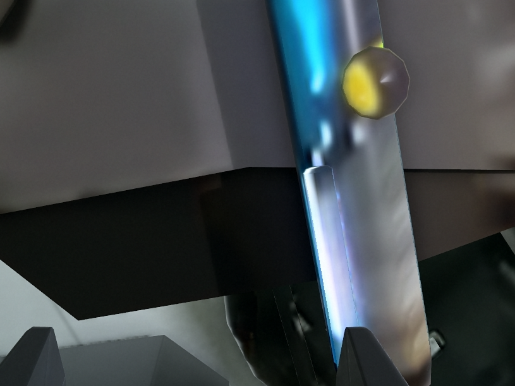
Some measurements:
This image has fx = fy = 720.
**What lateral correction lines the TCP up with point (21, 180) in mm?**
Left: 41 mm.

**Can you tell which is nearer the fingertips, point (27, 0) or point (392, 196)?**
Point (392, 196).

**What's the along-axis gap between the gripper tips and point (21, 180) in mm?**
59 mm.

